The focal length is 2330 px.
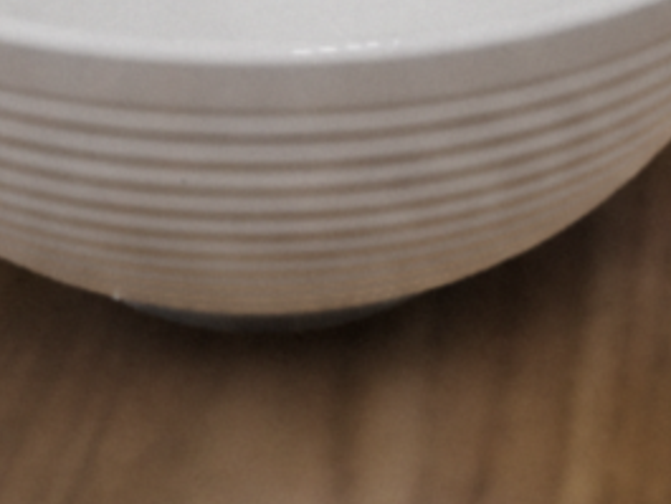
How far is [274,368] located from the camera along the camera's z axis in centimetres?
29.0

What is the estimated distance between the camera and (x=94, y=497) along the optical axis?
0.271 metres

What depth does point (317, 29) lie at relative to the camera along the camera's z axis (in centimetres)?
33.3

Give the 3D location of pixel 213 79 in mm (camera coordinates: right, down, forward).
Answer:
(-12, -16, 224)

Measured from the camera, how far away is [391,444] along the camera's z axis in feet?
0.914

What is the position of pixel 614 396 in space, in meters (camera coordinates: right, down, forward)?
(0.034, 0.018, 0.286)

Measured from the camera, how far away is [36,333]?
29.6 centimetres

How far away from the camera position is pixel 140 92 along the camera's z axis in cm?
22.7

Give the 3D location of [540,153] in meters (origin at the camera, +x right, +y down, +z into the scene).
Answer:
(0.021, -0.010, 0.244)

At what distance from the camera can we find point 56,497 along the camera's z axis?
0.271 meters

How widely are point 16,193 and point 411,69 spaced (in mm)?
47

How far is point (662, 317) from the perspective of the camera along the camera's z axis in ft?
0.980

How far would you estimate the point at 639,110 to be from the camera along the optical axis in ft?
0.818
